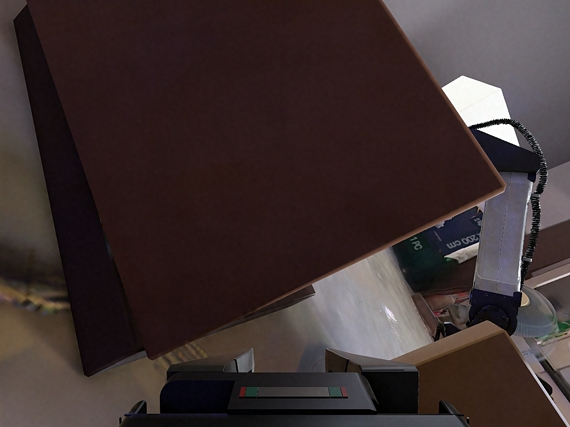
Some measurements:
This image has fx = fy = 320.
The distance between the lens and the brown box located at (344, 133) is 13.8 centimeters.
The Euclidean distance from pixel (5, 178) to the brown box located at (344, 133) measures 21.2 centimeters.
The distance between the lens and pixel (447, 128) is 12.4 centimeters.
